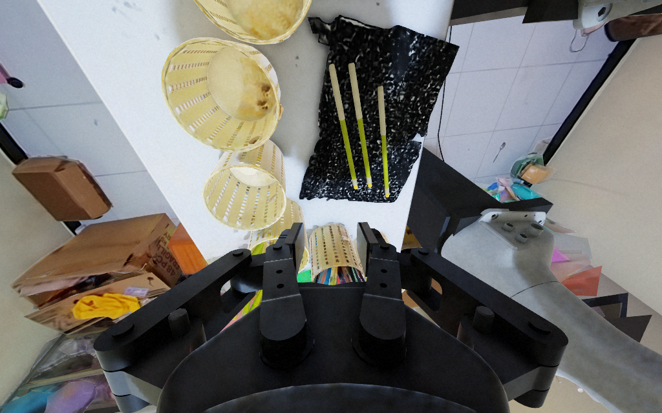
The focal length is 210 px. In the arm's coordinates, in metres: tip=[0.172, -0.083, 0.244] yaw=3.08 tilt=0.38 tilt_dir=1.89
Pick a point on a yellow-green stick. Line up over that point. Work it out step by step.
Yellow-green stick: pixel (332, 66)
Where the gripper would land: (310, 144)
Gap right in the picture ≈ 0.030 m
Gap up in the picture ≈ 0.093 m
Picture right, in the arm's axes = (cos(yaw), sin(yaw)) = (cos(3.08), sin(3.08)) = (-0.998, 0.062)
Picture up, in the arm's axes = (-sin(yaw), cos(yaw)) = (-0.062, -0.998)
Move = gap right × picture right + gap up × picture up = 0.030 × (-0.998, 0.062) + 0.093 × (-0.062, -0.998) = (-0.036, -0.091) m
New position = tip + move = (0.172, -0.083) + (-0.036, -0.091) = (0.136, -0.174) m
Length of the move = √((-0.036)² + (-0.091)²) = 0.098 m
Lined up before the move (within 0.02 m)? 0.098 ≥ 0.02, so no
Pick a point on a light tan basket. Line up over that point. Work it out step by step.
Light tan basket: pixel (225, 78)
Where the gripper would land: (310, 144)
Gap right in the picture ≈ -0.090 m
Gap up in the picture ≈ 0.083 m
Picture right, in the arm's axes = (cos(yaw), sin(yaw)) = (cos(3.08), sin(3.08)) = (-0.998, 0.062)
Picture up, in the arm's axes = (-sin(yaw), cos(yaw)) = (-0.062, -0.998)
Move = gap right × picture right + gap up × picture up = -0.090 × (-0.998, 0.062) + 0.083 × (-0.062, -0.998) = (0.085, -0.088) m
New position = tip + move = (0.172, -0.083) + (0.085, -0.088) = (0.257, -0.171) m
Length of the move = √(0.085² + (-0.088)²) = 0.122 m
Lined up before the move (within 0.02 m)? 0.122 ≥ 0.02, so no
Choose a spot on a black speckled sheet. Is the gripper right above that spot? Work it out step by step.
Black speckled sheet: pixel (409, 77)
Where the gripper would land: (310, 144)
Gap right in the picture ≈ 0.129 m
Gap up in the picture ≈ 0.080 m
Picture right, in the arm's axes = (cos(yaw), sin(yaw)) = (cos(3.08), sin(3.08)) = (-0.998, 0.062)
Picture up, in the arm's axes = (-sin(yaw), cos(yaw)) = (-0.062, -0.998)
Move = gap right × picture right + gap up × picture up = 0.129 × (-0.998, 0.062) + 0.080 × (-0.062, -0.998) = (-0.134, -0.072) m
New position = tip + move = (0.172, -0.083) + (-0.134, -0.072) = (0.038, -0.155) m
Length of the move = √((-0.134)² + (-0.072)²) = 0.152 m
Lined up (within 0.02 m)? 0.152 ≥ 0.02, so no
